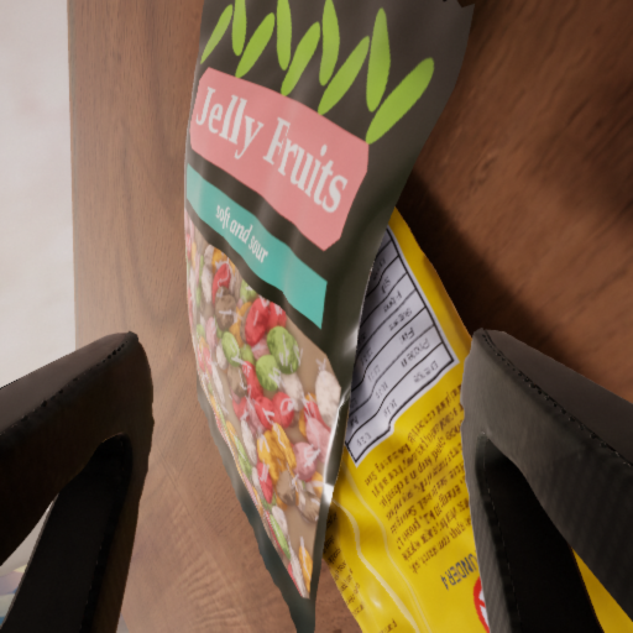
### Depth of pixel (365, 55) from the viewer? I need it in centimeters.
The depth is 12.3 cm.

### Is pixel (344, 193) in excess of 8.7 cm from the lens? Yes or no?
yes

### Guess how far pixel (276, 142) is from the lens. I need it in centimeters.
About 15.3 cm from the camera.

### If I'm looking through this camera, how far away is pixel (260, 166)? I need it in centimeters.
Close to 15.7 cm.

